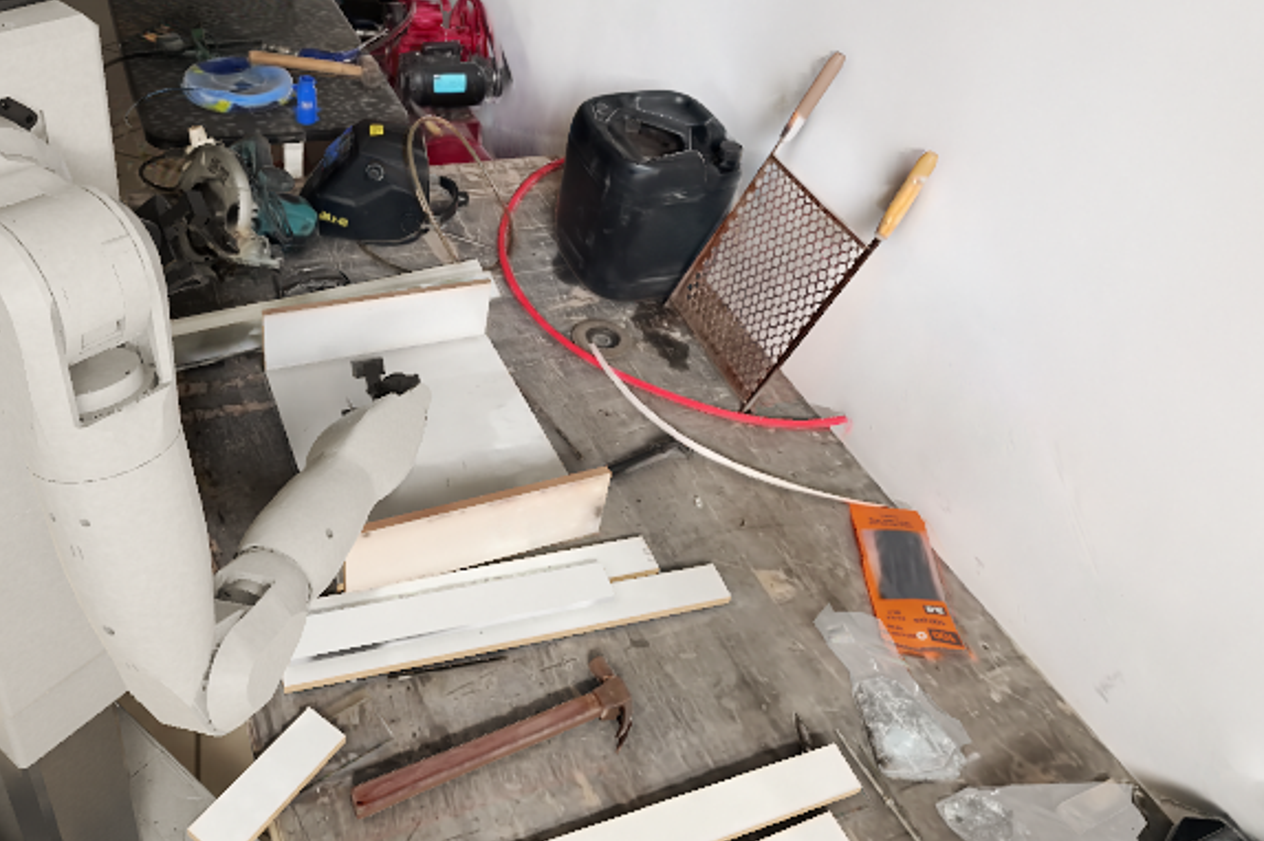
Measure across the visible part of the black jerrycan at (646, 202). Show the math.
True size ≈ 44.1 cm
Opposite edges: (630, 301), (665, 90)
Size in the image = √((665 − 630)² + (301 − 90)²) = 214 px
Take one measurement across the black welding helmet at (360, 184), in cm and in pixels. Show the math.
True size ≈ 22.8 cm
Opposite edges: (348, 127), (372, 239)
Size in the image = √((372 − 348)² + (239 − 127)²) = 115 px
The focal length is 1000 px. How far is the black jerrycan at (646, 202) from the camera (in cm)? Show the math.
Distance from the camera = focal length × true size ÷ size in the image = 1000 × 44.1 ÷ 214 = 206.1 cm
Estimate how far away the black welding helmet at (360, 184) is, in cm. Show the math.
Distance from the camera = focal length × true size ÷ size in the image = 1000 × 22.8 ÷ 115 = 198.3 cm
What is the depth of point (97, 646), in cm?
117.4
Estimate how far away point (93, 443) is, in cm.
72.1
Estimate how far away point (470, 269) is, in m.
2.012
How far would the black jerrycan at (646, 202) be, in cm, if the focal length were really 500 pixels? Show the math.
Distance from the camera = focal length × true size ÷ size in the image = 500 × 44.1 ÷ 214 = 103.0 cm
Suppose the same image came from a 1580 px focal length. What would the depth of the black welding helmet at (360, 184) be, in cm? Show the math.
Distance from the camera = focal length × true size ÷ size in the image = 1580 × 22.8 ÷ 115 = 313.3 cm
